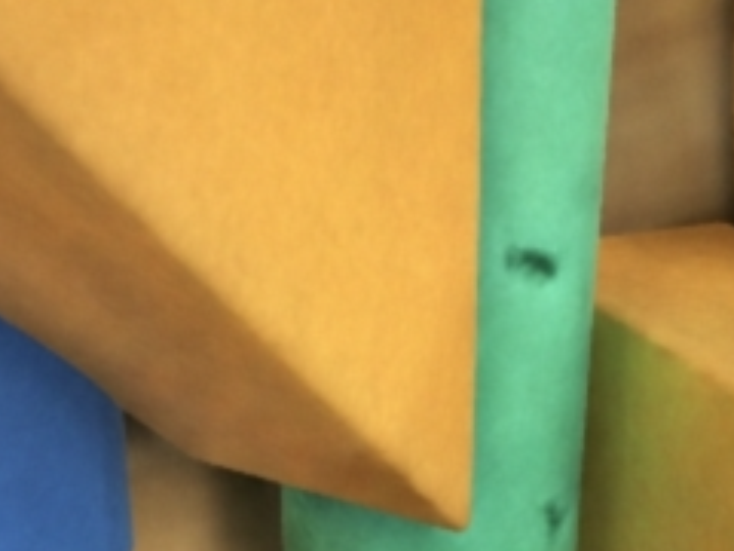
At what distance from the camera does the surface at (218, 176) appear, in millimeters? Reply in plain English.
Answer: The estimated depth of the surface at (218, 176) from the camera is 69 mm.
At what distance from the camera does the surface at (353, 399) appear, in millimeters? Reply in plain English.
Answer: The estimated depth of the surface at (353, 399) from the camera is 88 mm.
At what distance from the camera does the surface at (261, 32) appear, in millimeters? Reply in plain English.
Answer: The estimated depth of the surface at (261, 32) from the camera is 70 mm.
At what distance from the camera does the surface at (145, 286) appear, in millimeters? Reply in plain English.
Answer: The estimated depth of the surface at (145, 286) from the camera is 75 mm.
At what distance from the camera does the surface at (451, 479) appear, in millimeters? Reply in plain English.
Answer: The estimated depth of the surface at (451, 479) from the camera is 109 mm.
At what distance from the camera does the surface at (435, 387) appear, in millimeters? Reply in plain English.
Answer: The estimated depth of the surface at (435, 387) from the camera is 102 mm.
